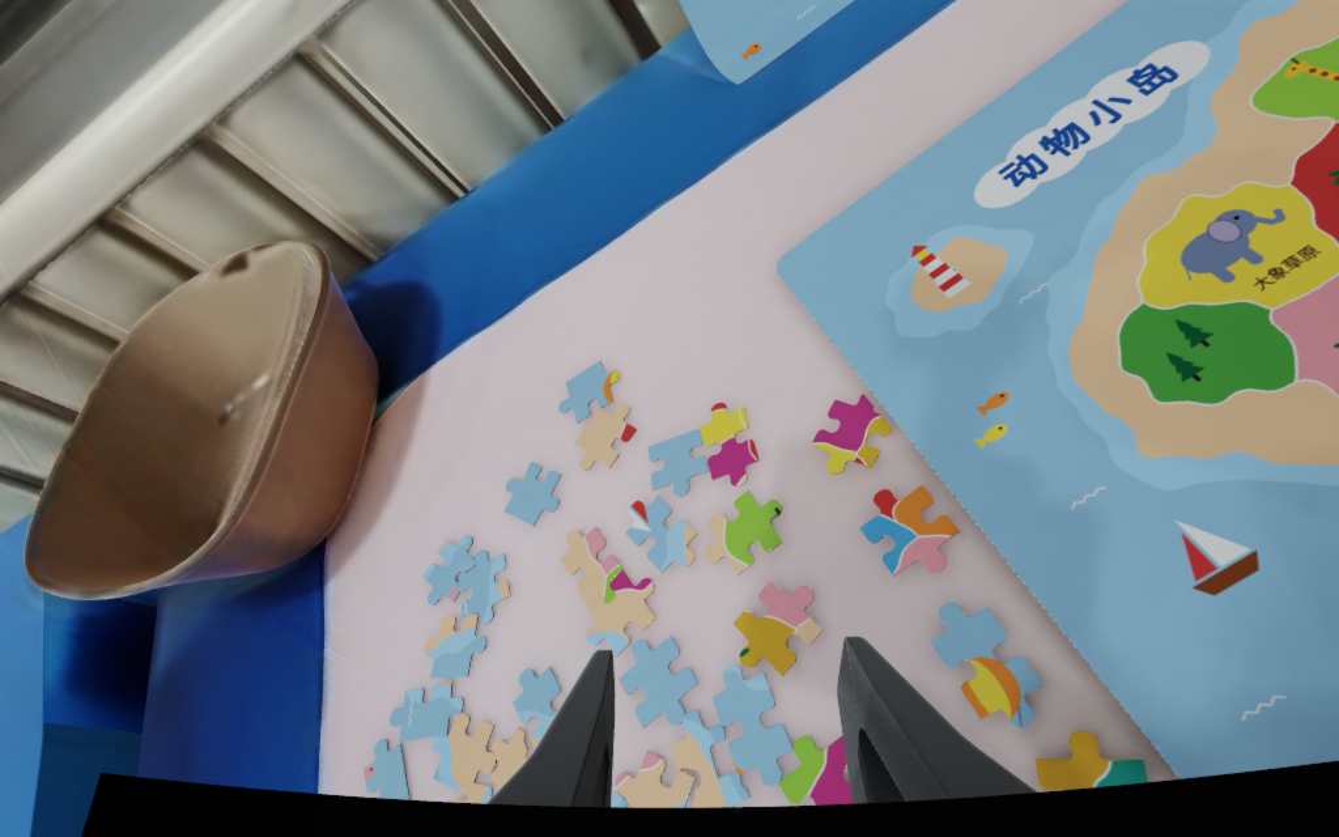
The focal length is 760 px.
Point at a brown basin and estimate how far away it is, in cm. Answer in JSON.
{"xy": [254, 427], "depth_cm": 51.2}
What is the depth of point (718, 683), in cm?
27.9
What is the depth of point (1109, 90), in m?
0.305
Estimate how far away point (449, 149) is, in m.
0.505
